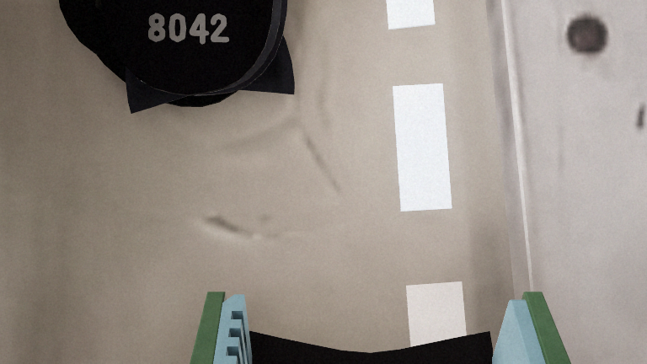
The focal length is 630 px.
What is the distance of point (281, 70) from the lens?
0.203m

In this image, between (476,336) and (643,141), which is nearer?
(476,336)

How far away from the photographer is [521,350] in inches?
4.52

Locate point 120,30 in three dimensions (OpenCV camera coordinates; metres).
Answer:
(-0.062, -0.047, 0.194)

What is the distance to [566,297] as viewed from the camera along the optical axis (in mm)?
184

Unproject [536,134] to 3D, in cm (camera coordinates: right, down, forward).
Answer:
(6.4, -1.4, 18.9)

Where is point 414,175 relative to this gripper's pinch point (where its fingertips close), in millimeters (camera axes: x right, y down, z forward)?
(19, -33, 73)

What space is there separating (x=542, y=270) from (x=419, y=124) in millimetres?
59

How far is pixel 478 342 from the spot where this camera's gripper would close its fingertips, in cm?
2.4

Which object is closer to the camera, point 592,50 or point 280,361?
point 280,361

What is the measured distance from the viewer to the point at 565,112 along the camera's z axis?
190mm

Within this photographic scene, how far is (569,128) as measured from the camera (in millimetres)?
189

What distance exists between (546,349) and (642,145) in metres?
0.103

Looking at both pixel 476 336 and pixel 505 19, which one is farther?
pixel 505 19

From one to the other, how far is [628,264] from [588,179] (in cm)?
2.7

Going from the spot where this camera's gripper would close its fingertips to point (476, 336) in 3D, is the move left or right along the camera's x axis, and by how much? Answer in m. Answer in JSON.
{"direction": "right", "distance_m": 0.023}

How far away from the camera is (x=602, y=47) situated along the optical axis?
192mm

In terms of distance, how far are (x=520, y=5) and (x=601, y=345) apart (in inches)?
4.09

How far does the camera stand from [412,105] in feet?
0.673

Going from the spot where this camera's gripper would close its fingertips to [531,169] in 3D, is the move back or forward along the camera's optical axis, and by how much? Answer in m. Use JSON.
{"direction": "forward", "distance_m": 0.058}

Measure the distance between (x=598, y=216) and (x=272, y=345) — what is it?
0.109 m

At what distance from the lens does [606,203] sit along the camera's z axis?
0.187 m

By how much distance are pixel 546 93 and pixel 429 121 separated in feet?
0.120

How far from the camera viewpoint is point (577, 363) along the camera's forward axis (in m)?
0.182

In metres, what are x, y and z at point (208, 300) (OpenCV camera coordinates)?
(-0.022, 0.023, 0.121)
